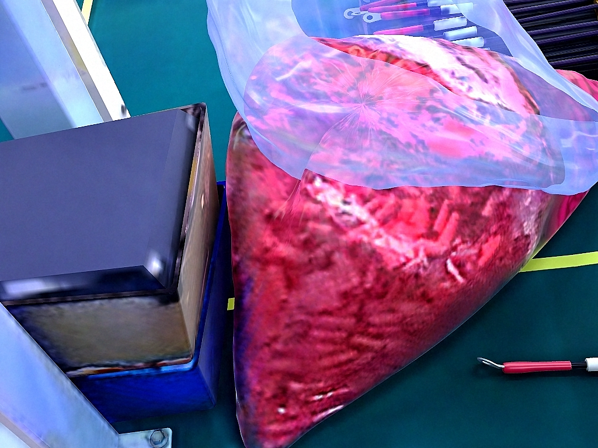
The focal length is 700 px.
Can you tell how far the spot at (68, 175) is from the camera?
~36.9 centimeters.

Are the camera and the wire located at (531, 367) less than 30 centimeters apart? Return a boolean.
False

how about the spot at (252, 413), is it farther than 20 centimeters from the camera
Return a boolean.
True

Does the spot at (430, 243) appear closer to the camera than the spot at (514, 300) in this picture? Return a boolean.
True

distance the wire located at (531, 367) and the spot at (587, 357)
~3.6 centimeters.

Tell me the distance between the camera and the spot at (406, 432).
~40.8 centimeters.

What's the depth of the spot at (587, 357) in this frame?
~41.9 centimeters.

